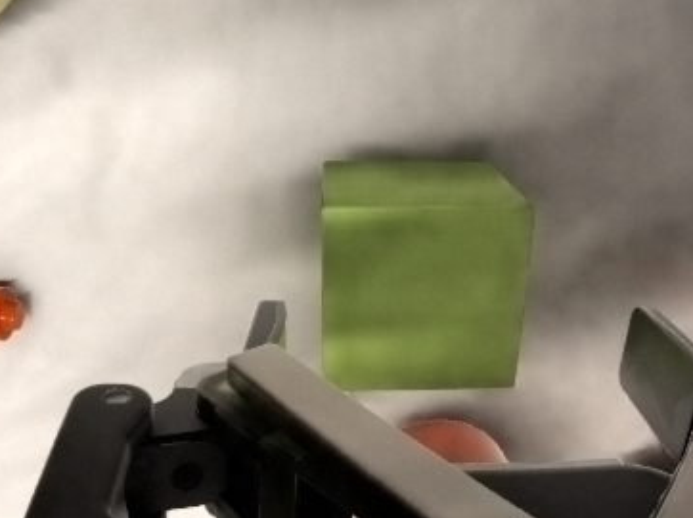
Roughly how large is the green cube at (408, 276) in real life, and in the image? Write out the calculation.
Physical span ≈ 5.4 cm
Edges: (321, 276), (527, 276)
Span in pixels = 527 − 321 = 206 px
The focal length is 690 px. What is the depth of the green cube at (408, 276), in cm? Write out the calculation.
Depth = focal length × physical span / span in pixels = 690 × 5.4 / 206 = 18.1 cm
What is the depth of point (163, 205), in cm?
22.2
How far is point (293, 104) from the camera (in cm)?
21.2
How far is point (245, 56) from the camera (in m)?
0.21
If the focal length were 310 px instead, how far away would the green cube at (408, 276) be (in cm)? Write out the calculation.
Depth = focal length × physical span / span in pixels = 310 × 5.4 / 206 = 8.1 cm
